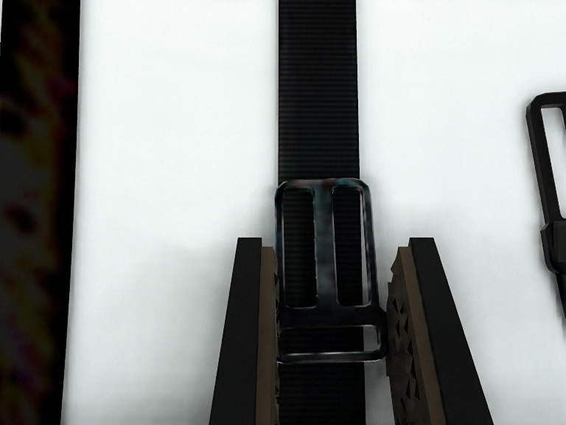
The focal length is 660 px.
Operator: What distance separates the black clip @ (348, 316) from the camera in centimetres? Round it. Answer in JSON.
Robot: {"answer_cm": 12}
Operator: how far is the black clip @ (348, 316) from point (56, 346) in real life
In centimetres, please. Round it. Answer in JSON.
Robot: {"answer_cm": 6}
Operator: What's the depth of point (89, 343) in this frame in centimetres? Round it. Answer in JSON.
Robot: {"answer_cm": 13}
